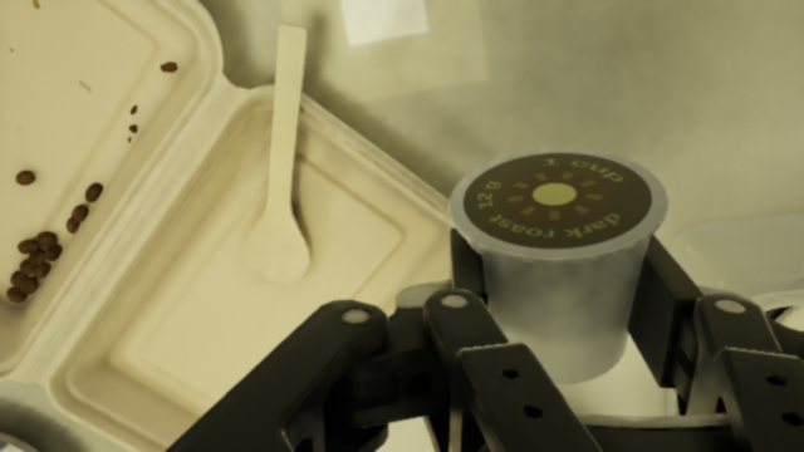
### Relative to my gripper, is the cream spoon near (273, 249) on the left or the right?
Left

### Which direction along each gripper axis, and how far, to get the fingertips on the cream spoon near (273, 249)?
0.111 m to the left; 0.068 m down; 0.159 m forward

